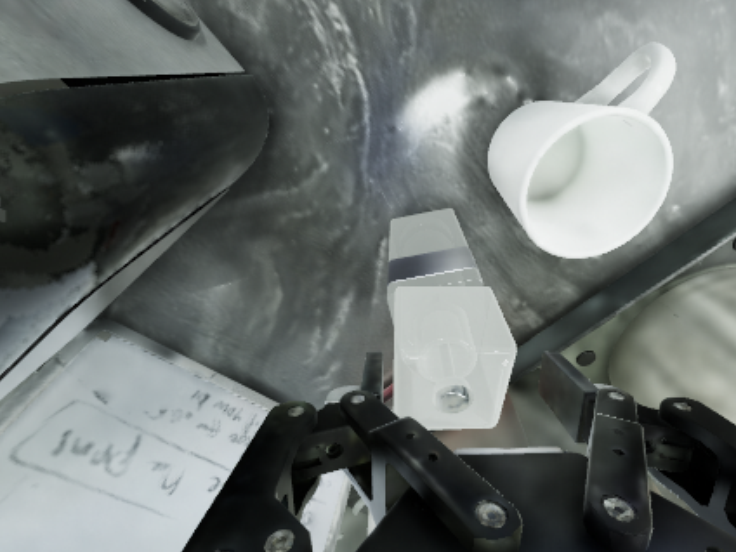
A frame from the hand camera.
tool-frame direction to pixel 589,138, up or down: up
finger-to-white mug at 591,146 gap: 16.2 cm
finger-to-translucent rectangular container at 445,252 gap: 6.2 cm
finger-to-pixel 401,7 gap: 19.2 cm
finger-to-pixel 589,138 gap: 16.4 cm
